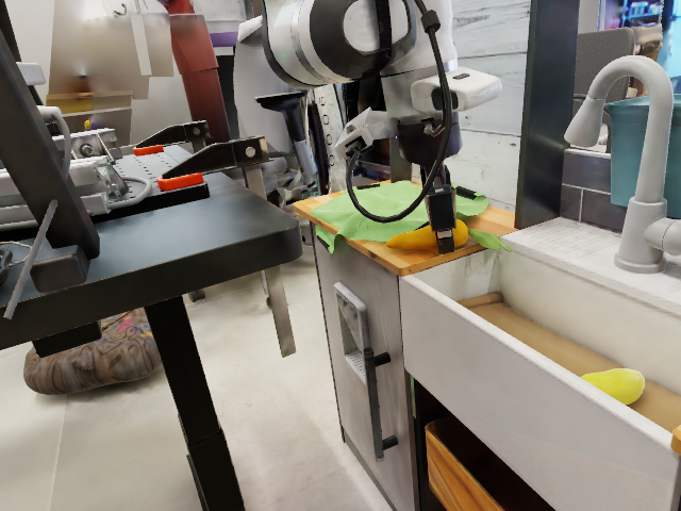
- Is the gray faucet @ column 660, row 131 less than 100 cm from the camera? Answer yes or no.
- yes
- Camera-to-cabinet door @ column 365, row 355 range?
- roughly 66.2 cm
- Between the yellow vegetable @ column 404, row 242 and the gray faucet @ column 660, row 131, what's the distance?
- roughly 30.0 cm
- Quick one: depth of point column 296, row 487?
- roughly 98.4 cm
